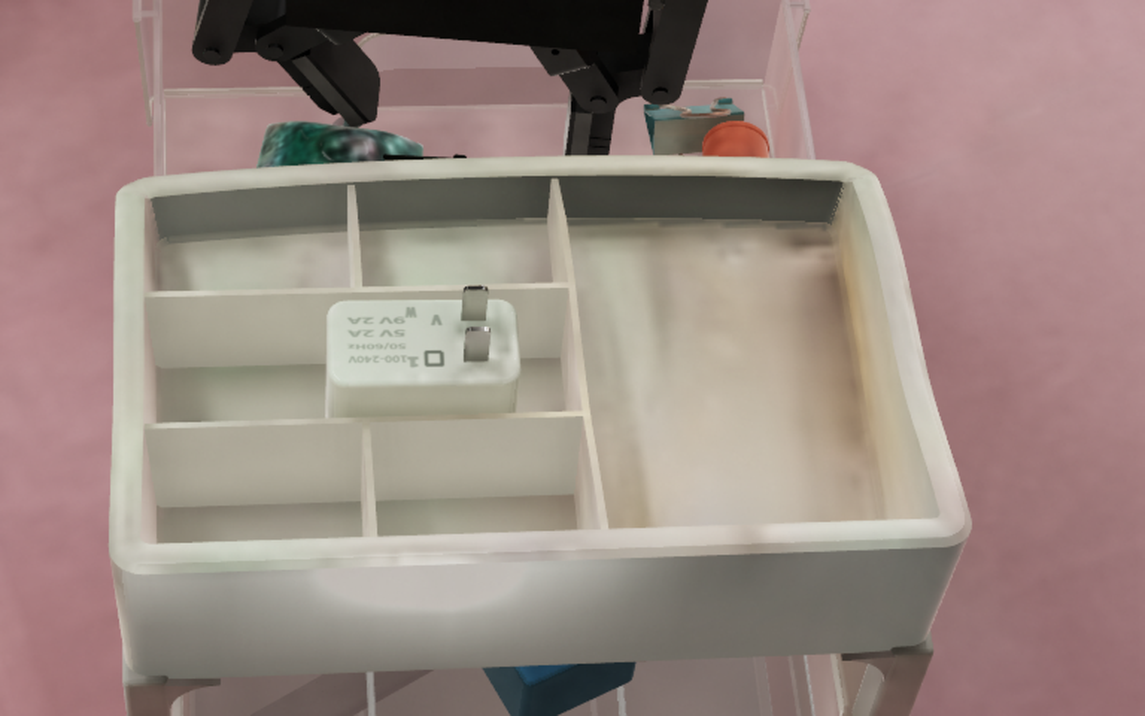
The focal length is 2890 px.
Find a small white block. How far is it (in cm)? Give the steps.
Pixel: (395, 343)
Edge pixels: (326, 354), (518, 348)
Size in the image = sqrt((518 - 326)^2 + (354 - 348)^2) = 192 px
Real size ≈ 4.9 cm
Depth = focal length * real size / size in the image = 2890 * 4.9 / 192 = 73.8 cm
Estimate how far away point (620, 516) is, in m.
0.774
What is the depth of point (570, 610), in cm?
72.9
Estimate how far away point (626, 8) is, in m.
0.727
